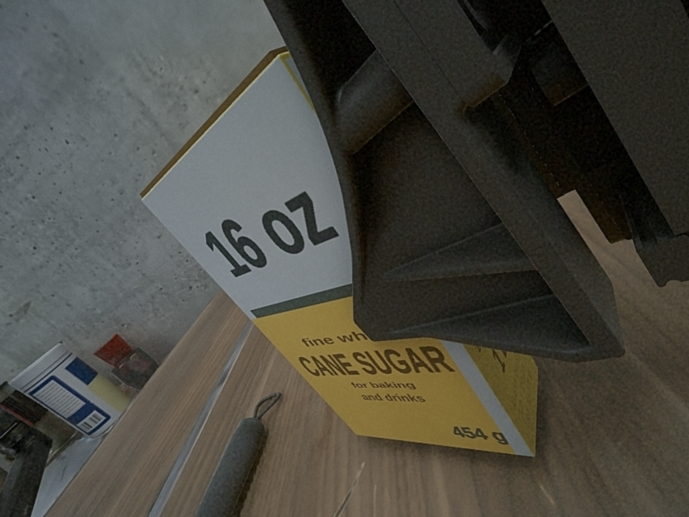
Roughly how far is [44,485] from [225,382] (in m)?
0.69

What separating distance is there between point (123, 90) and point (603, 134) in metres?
0.84

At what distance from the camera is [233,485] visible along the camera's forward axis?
0.23 metres

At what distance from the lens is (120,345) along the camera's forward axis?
0.90 m

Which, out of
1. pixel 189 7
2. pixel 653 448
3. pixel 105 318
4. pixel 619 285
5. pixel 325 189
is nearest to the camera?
pixel 325 189

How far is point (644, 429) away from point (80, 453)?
102.5cm

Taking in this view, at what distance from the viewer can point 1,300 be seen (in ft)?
3.14

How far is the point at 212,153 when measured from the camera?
0.11 m

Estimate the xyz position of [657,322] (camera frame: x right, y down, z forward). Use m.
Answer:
(0.154, 0.032, 0.160)

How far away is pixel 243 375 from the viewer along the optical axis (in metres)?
0.40

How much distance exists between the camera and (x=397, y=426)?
16.5cm

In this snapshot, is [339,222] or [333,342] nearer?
[339,222]

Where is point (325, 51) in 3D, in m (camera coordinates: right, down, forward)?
(-0.003, -0.035, 0.057)

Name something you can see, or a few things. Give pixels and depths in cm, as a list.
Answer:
- canister (94, 399): 77.9 cm
- red cup (111, 351): 88.3 cm
- gray brush (234, 452): 24.8 cm

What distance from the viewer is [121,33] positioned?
2.083 ft

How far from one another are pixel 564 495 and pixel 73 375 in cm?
95.0

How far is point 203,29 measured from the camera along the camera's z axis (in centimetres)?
61.9

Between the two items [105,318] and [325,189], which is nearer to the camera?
[325,189]
